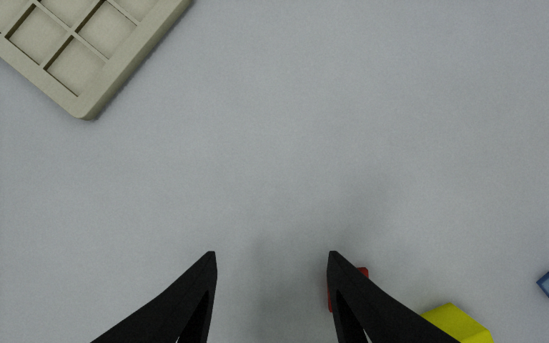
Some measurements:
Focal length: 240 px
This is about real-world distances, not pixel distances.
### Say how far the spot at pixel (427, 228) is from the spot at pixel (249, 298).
I'd say 12.4 centimeters.

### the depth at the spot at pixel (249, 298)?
Maybe 15.6 centimeters.

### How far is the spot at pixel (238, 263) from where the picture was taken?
About 15.6 centimeters from the camera.

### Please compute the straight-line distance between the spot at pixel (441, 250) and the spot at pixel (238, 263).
Straight line: 13.2 centimeters.

